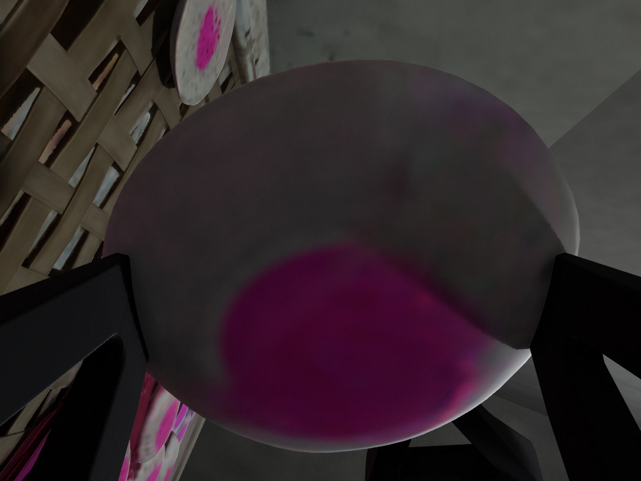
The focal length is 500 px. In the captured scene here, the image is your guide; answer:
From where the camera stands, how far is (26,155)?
0.209 metres

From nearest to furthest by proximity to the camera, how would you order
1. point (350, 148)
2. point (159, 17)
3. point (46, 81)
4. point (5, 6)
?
point (350, 148) < point (5, 6) < point (46, 81) < point (159, 17)

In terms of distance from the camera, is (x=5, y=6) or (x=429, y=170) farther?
(x=5, y=6)

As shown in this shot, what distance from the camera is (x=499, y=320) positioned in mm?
76

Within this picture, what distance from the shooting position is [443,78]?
66 millimetres

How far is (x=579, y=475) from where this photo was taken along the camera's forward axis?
6.9 centimetres

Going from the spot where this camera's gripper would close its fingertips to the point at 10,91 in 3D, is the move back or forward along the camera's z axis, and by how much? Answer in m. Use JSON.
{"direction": "forward", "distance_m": 0.127}

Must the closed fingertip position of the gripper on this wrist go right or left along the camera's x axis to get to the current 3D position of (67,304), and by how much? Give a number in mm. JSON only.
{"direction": "left", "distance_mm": 32}

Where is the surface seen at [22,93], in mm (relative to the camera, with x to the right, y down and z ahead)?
(-131, -65, 219)

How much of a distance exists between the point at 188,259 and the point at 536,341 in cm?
5.7

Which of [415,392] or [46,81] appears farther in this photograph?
[46,81]

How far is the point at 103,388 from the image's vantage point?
0.230ft

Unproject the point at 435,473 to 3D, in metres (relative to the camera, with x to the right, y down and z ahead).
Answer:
(0.043, 0.088, 0.188)

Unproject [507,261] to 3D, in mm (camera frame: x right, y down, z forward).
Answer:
(27, 3, 71)

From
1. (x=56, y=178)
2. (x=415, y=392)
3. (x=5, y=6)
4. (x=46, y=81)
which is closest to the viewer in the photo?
(x=415, y=392)

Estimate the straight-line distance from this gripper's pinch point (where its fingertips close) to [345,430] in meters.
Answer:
0.028

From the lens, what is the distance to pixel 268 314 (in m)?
0.074

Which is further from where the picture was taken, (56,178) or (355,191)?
(56,178)

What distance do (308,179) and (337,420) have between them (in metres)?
0.047

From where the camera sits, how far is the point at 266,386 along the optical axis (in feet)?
0.270

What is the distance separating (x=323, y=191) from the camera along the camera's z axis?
64 mm

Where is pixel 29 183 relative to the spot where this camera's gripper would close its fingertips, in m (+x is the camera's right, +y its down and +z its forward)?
(-0.131, -0.032, 0.134)

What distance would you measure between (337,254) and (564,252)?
0.120ft

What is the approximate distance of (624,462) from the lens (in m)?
0.064

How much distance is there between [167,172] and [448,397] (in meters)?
0.059

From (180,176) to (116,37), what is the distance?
212 millimetres
